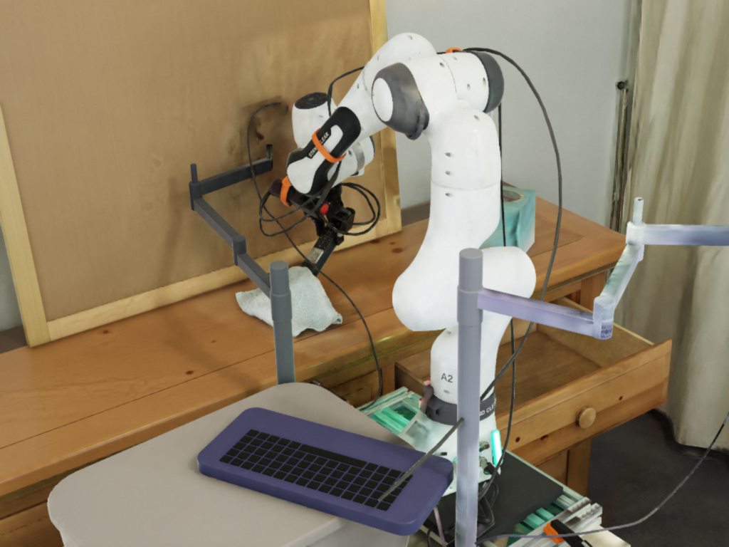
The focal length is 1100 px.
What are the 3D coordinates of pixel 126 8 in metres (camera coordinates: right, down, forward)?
(-0.455, -0.505, 2.104)

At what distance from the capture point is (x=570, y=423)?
2.24 m

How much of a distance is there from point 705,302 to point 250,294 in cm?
130.7

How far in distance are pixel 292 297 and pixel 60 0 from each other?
729 mm

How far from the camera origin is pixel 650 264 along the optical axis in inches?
124.01

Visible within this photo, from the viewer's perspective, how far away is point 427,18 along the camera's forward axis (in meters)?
2.60

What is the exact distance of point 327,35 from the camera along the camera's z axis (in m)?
2.37

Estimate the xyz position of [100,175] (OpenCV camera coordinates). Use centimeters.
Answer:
(-51.9, -19.3, 216.7)

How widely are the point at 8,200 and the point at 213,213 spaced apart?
383 mm

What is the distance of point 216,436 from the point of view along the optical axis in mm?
1747

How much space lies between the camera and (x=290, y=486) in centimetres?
163.0

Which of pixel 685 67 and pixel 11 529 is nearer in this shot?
pixel 11 529

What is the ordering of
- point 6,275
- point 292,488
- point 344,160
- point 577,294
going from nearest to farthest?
point 292,488
point 344,160
point 6,275
point 577,294

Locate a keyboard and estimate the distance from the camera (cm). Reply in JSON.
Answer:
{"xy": [329, 486], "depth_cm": 162.4}

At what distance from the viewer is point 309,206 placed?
2154 mm

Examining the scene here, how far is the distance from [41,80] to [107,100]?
0.13 metres

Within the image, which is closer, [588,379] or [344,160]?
[344,160]

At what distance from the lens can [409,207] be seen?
2752 millimetres
